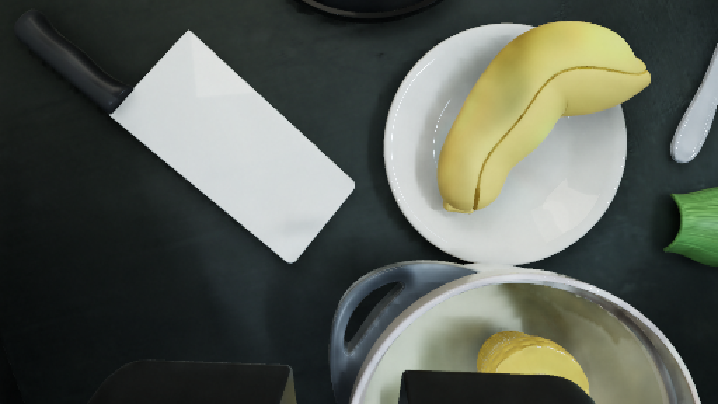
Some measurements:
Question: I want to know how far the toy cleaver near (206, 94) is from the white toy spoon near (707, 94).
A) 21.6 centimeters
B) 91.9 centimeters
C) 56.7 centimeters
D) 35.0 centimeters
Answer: A

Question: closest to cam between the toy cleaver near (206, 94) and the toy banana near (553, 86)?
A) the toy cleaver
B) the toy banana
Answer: B

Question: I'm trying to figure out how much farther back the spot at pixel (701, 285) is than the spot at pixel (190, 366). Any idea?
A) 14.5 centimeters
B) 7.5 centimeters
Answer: A

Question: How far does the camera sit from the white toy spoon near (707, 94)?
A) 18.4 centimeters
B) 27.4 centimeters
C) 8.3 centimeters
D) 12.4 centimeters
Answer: A

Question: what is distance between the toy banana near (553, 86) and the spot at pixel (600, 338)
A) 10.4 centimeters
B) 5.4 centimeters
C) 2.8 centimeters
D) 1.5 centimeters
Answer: A

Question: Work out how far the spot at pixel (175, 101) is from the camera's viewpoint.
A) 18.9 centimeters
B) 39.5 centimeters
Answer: A

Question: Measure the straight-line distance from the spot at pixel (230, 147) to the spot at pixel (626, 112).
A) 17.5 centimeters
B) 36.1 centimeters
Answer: A

